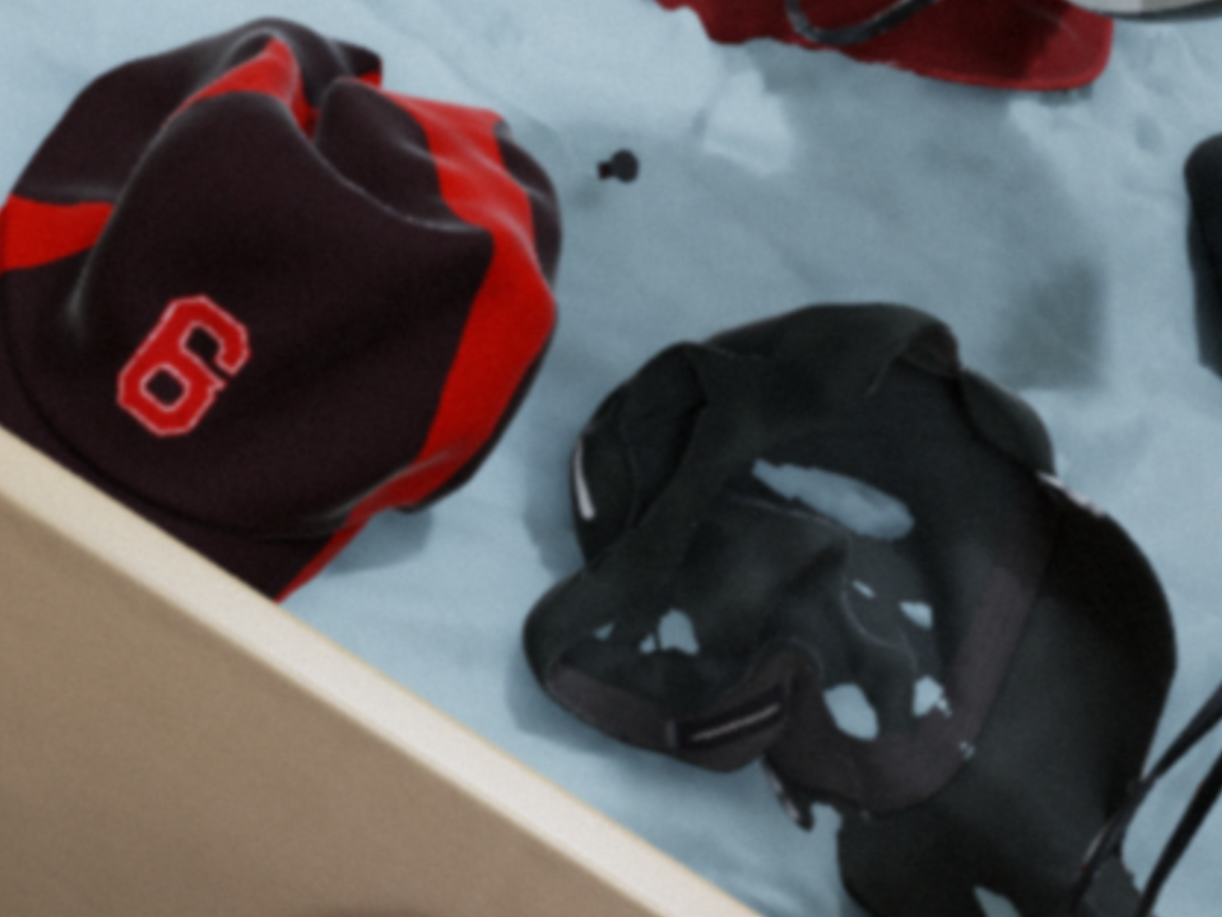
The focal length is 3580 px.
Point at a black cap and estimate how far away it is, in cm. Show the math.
Location: (1020, 815)
Edge pixels: (761, 763), (1012, 391)
Span in pixels = sqrt((1012 - 761)^2 + (763 - 391)^2) = 449 px
Physical span ≈ 14.6 cm
Depth = focal length * physical span / span in pixels = 3580 * 14.6 / 449 = 116.4 cm
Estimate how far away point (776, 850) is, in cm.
111.0
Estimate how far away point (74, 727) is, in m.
0.979
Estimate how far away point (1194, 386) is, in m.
1.320
